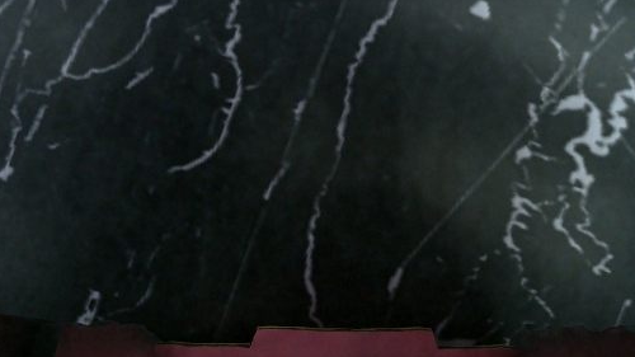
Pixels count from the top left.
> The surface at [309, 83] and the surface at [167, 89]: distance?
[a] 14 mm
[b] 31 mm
b
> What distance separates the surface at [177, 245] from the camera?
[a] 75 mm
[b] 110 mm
b
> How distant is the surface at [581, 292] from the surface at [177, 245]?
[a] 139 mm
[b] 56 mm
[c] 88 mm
c
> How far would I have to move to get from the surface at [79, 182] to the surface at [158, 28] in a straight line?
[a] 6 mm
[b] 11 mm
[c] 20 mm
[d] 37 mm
d
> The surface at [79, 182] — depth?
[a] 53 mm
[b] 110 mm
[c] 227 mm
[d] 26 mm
b
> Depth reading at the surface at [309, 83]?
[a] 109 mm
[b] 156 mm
a
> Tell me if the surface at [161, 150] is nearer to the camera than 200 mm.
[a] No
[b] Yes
b
